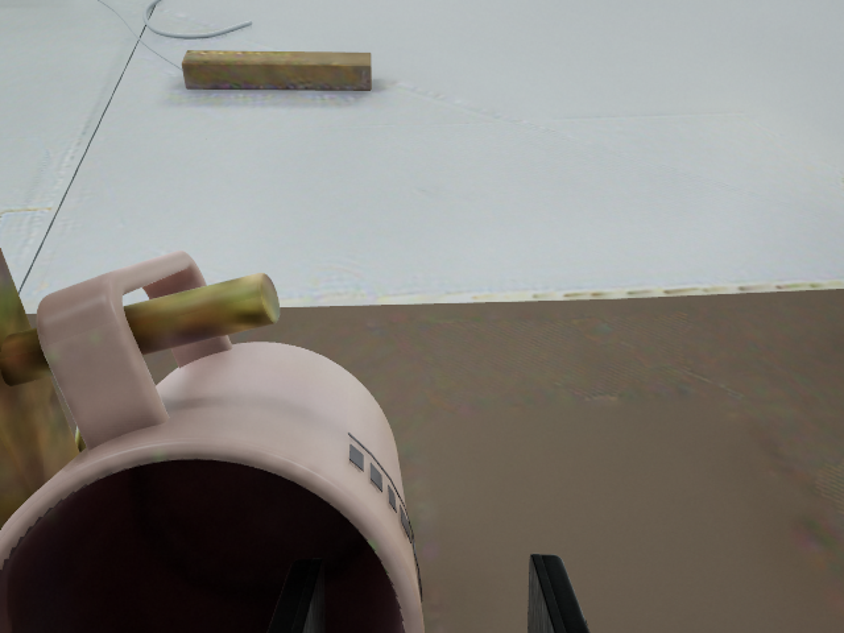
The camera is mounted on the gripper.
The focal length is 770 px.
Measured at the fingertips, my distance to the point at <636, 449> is 28.8 centimetres.
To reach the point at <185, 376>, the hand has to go left.
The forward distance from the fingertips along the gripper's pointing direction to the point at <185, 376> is 3.1 centimetres.
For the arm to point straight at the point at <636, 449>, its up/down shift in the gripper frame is 5.6 centimetres down.
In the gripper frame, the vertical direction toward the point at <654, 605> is down.
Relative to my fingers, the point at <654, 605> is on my right.
